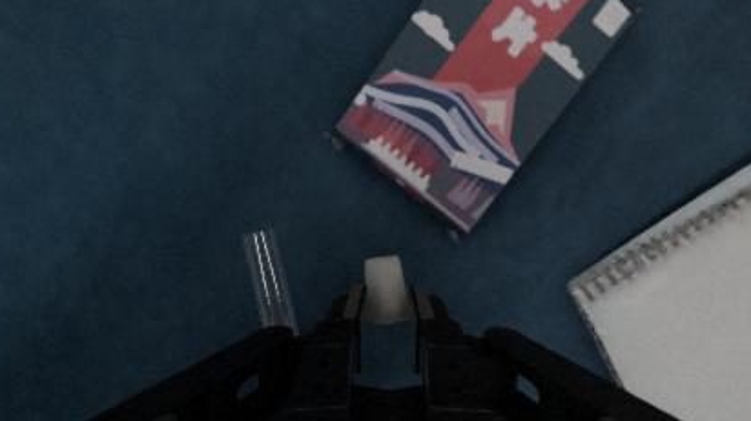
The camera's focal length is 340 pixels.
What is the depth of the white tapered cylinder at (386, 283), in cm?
14.2
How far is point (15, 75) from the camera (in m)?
0.20
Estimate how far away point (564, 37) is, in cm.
18.2
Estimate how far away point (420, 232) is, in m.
0.22
